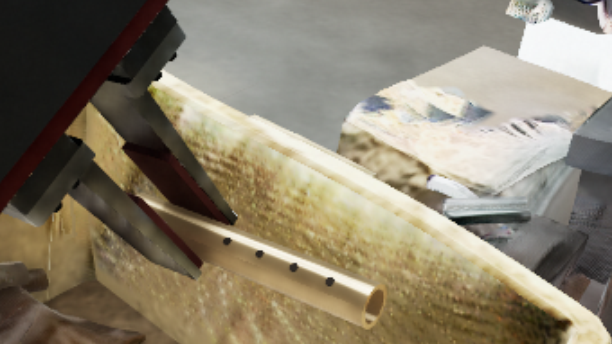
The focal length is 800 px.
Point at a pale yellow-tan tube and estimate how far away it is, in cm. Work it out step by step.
Pixel: (276, 263)
Edges: (249, 280), (265, 239)
Apparent span = sqrt((265 - 249)^2 + (280 - 239)^2) = 44 px
Actual span: about 1.5 cm
Depth = focal length * actual span / apparent span = 800 * 1.5 / 44 = 27.3 cm
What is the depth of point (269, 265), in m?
0.26
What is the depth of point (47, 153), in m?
0.21
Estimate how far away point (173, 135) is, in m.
0.25
